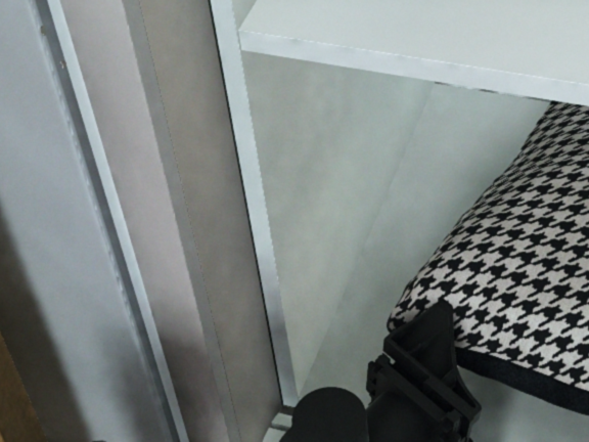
**What's the range from the camera to the spot at pixel (432,239)?**
129.8 centimeters

**What's the range from the camera to the spot at pixel (423,47)?**
83.0 centimeters

**What's the range from the camera to the spot at pixel (576,153)?**
116.6 centimeters

**What's the range from the camera to the spot at pixel (121,205)?**
87.8 centimeters

**What's the range from the camera to the spot at pixel (263,246)?**
102.5 centimeters

**What's the range from the camera to the spot at pixel (548,409)?**
113.9 centimeters

